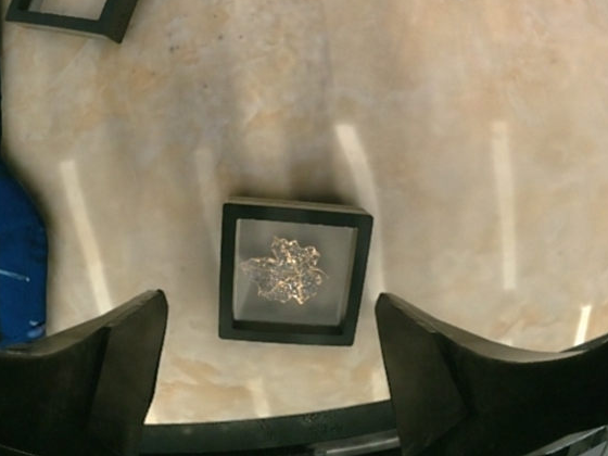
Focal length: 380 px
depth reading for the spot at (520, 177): 19.6 centimeters
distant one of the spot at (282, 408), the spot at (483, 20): the spot at (282, 408)
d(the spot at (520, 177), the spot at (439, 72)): 7.8 centimeters
